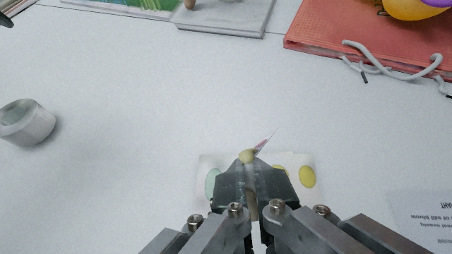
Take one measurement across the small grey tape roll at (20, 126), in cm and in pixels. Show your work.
Physical size ≈ 6.8 cm
Edges: (27, 98), (27, 146)
Apparent size = 146 − 98 = 48 px
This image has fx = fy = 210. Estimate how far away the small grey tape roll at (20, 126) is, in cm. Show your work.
Distance from the camera = focal length × physical size / apparent size = 210 × 6.8 / 48 = 29.8 cm
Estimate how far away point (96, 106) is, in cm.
32.5
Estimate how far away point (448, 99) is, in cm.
27.6
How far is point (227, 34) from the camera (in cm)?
38.4
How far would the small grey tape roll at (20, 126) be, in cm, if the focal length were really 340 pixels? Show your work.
Distance from the camera = focal length × physical size / apparent size = 340 × 6.8 / 48 = 48.2 cm
